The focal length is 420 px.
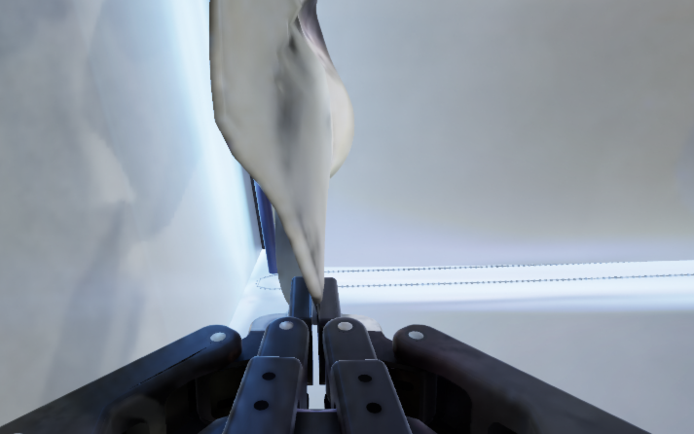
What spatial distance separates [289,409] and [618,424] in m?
0.063

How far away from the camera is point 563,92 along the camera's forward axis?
1.397 ft

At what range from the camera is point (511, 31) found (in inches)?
15.87

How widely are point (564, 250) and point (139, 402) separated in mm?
500

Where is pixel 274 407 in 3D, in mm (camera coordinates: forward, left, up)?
(80, 14, -35)

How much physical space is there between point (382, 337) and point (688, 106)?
459mm

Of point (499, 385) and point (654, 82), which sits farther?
point (654, 82)

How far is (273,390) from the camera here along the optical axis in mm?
85

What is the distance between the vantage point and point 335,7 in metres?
0.404

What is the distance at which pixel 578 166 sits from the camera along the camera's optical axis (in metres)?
0.459

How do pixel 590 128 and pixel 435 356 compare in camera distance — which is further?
pixel 590 128

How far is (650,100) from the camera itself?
16.80 inches

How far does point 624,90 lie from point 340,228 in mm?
316

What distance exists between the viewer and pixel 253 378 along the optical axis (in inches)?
3.49

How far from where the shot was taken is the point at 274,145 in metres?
0.121

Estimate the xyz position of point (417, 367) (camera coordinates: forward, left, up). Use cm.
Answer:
(11.2, -1.7, -3.8)

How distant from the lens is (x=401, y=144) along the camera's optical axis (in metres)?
0.456

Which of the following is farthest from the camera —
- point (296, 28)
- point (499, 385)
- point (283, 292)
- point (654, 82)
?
point (654, 82)

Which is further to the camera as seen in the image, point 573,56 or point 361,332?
point 573,56

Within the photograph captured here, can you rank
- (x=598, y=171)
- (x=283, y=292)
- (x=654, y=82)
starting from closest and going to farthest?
(x=283, y=292)
(x=654, y=82)
(x=598, y=171)

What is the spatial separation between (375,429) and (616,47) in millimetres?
453

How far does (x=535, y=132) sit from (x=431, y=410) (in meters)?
0.393

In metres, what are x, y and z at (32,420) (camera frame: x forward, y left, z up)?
(0.079, 0.061, -0.039)
